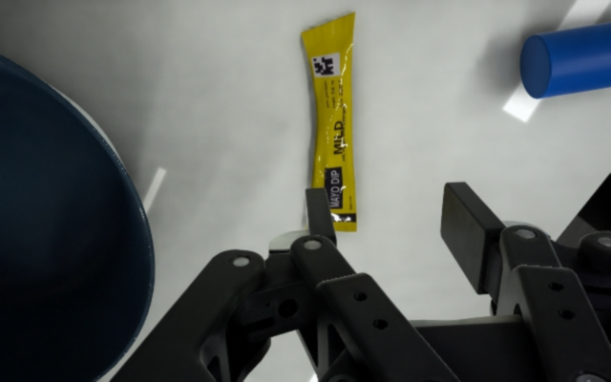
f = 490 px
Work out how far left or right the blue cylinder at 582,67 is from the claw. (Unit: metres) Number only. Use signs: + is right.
0.097
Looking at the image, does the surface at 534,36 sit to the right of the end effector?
Yes.
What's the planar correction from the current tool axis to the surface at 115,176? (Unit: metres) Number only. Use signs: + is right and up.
[-0.119, -0.014]
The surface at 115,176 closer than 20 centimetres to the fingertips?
Yes.
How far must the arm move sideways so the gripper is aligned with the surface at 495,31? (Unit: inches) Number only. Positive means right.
2.7
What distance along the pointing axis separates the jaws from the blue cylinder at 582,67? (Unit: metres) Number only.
0.056
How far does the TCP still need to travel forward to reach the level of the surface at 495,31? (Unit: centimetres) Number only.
8.6
